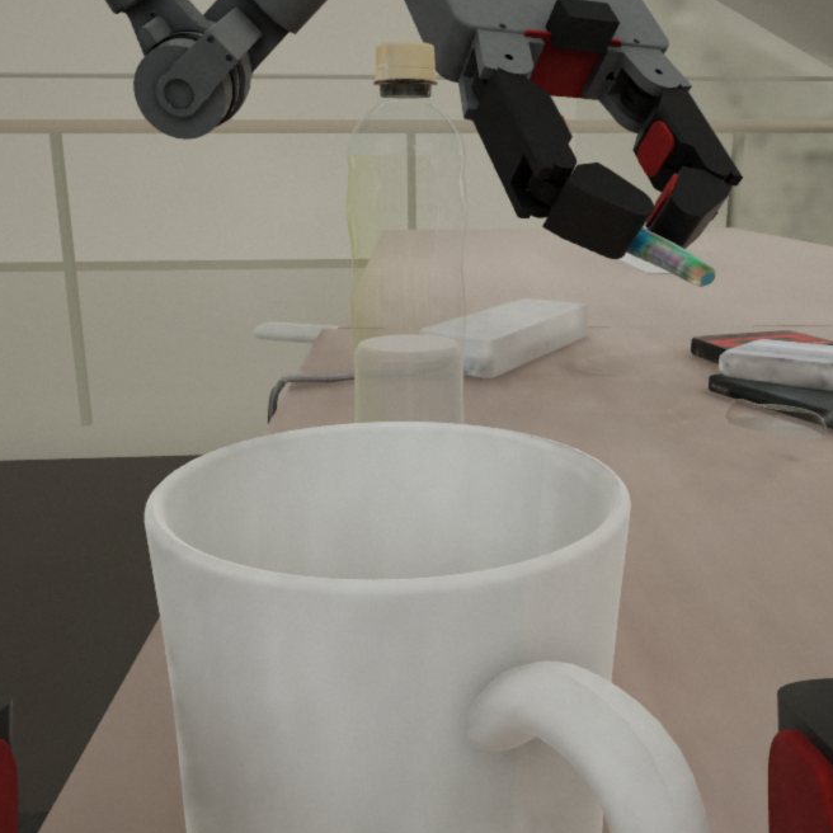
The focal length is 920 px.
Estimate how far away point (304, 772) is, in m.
0.14
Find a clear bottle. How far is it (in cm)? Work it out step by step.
Pixel: (417, 323)
Edges: (352, 251), (463, 251)
Size in pixels = 463 - 352 = 111 px
Physical size ≈ 5.7 cm
Depth = focal length × physical size / size in pixels = 920 × 5.7 / 111 = 47.2 cm
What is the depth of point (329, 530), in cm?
21.2
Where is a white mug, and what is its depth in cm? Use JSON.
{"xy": [483, 740], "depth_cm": 13.8}
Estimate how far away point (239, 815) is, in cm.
14.9
